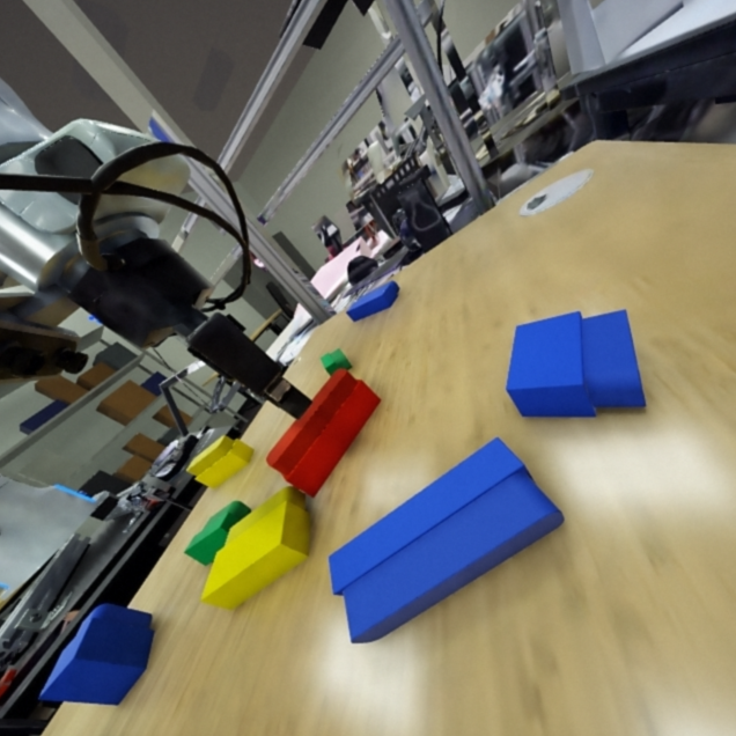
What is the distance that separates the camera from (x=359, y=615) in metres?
0.126

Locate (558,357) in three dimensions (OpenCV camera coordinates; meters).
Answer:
(0.115, -0.006, 0.150)

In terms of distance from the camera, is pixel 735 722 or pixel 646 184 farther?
pixel 646 184

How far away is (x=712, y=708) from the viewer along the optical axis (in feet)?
0.242

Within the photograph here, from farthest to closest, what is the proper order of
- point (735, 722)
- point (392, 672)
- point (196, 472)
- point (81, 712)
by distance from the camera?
point (196, 472) > point (81, 712) > point (392, 672) > point (735, 722)

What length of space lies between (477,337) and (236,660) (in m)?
0.339

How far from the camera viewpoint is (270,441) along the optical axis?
426mm

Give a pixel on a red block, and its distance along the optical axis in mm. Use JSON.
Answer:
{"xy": [314, 458], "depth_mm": 251}

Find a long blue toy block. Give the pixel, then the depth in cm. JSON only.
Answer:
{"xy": [385, 574], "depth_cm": 13.0}

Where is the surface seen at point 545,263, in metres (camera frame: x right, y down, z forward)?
(0.198, -0.116, 0.275)

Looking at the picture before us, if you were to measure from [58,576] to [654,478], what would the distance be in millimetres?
956

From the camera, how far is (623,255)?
0.213m

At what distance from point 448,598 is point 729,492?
0.421ft

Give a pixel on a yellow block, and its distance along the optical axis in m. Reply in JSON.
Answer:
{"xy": [271, 528], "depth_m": 0.211}

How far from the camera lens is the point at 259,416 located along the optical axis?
0.566 metres

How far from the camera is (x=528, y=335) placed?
0.579 feet

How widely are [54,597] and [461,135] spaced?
3.838 ft

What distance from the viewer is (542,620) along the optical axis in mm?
105

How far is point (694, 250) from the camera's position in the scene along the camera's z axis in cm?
17.5

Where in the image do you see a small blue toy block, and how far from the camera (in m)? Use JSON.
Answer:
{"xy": [549, 377], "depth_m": 0.144}

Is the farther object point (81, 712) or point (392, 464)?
point (81, 712)

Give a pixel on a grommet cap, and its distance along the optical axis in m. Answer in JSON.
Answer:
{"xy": [567, 182], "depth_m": 0.372}
